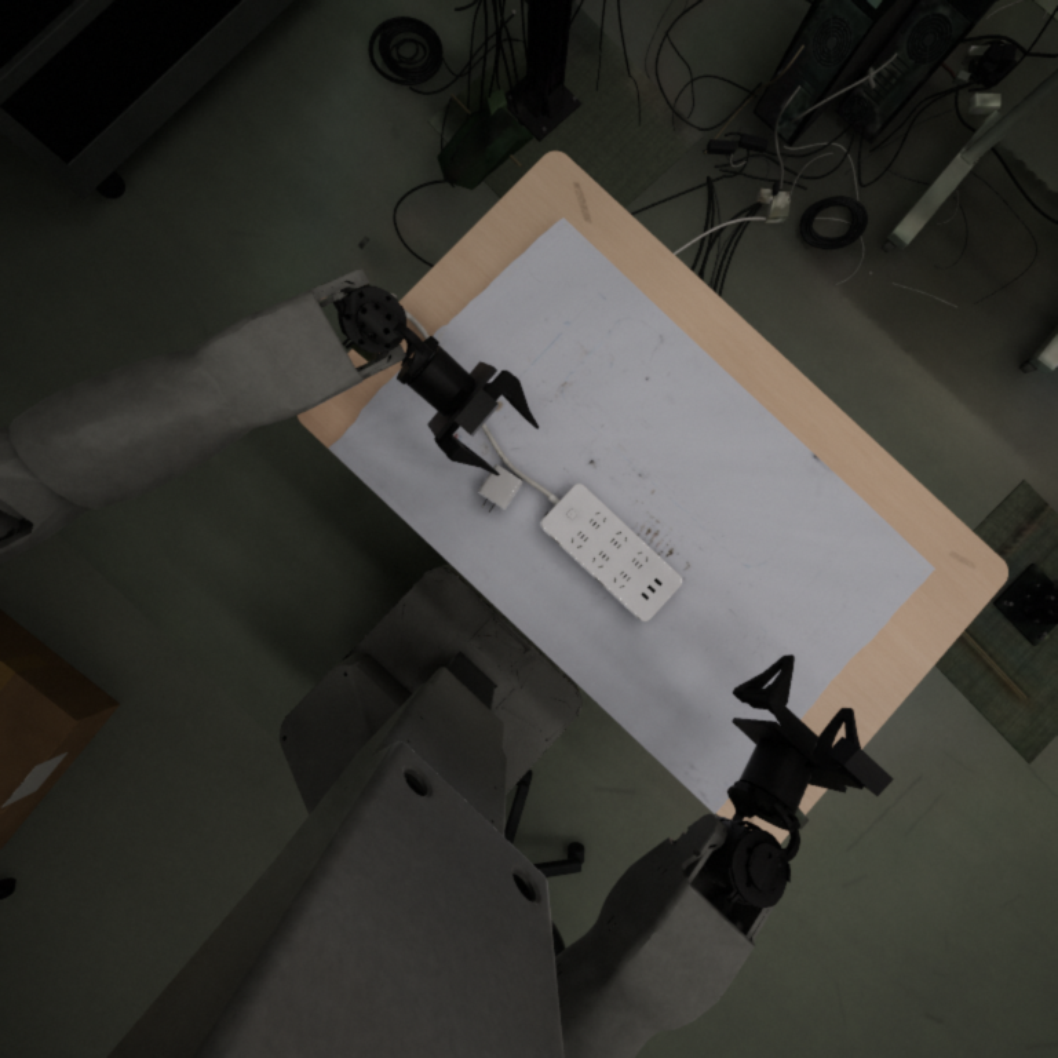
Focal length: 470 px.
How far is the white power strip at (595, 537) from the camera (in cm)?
67.5
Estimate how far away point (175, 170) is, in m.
1.39
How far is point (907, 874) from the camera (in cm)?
135.9
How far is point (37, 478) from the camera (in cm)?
39.3
